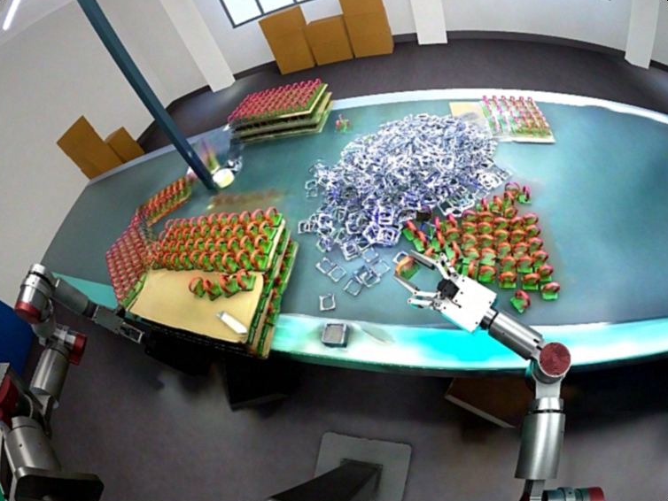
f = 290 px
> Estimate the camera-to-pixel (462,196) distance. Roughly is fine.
approx. 80 cm
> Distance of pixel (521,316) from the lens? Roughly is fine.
approx. 59 cm
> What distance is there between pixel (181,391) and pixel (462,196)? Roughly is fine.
approx. 189 cm
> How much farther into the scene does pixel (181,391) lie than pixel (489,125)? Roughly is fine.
approx. 55 cm
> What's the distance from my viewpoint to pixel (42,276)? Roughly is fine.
approx. 37 cm
